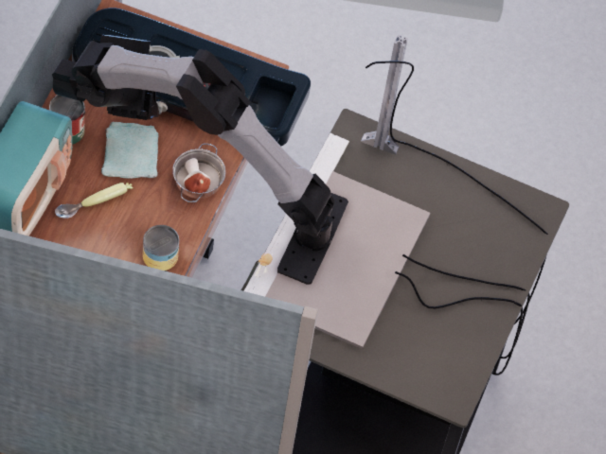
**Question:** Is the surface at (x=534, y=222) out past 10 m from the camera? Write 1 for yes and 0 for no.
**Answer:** 0

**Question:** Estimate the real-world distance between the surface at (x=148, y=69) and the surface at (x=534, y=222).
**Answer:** The segment joining the surface at (x=148, y=69) and the surface at (x=534, y=222) has a length of 0.81 m.

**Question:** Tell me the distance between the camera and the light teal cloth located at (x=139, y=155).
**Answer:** The range from the camera to the light teal cloth located at (x=139, y=155) is 4.38 m.

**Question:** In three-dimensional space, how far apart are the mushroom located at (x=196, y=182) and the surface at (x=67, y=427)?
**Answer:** The Euclidean distance from the mushroom located at (x=196, y=182) to the surface at (x=67, y=427) measures 0.64 m.

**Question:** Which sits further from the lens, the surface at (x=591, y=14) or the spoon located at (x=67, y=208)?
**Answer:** Of the spoon located at (x=67, y=208) and the surface at (x=591, y=14), the one sitting further away is the surface at (x=591, y=14).

